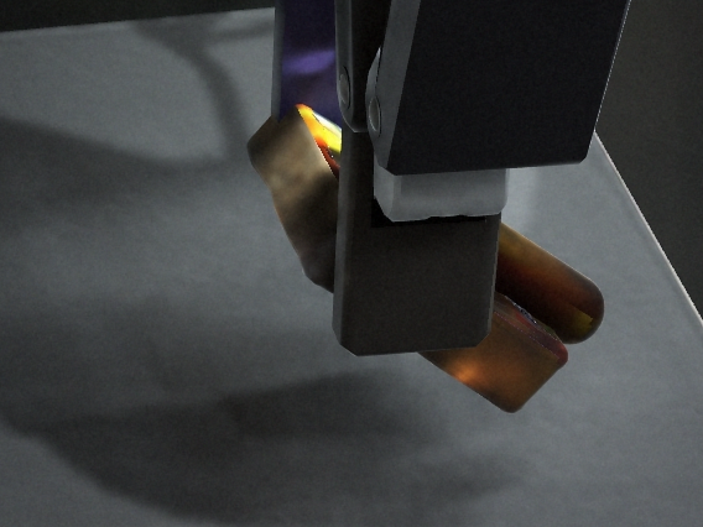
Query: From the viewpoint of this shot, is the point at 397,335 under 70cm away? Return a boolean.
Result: True
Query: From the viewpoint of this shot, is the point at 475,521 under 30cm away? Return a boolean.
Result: False
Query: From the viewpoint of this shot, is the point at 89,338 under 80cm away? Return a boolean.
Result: True
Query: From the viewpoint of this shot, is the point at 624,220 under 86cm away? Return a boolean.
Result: True
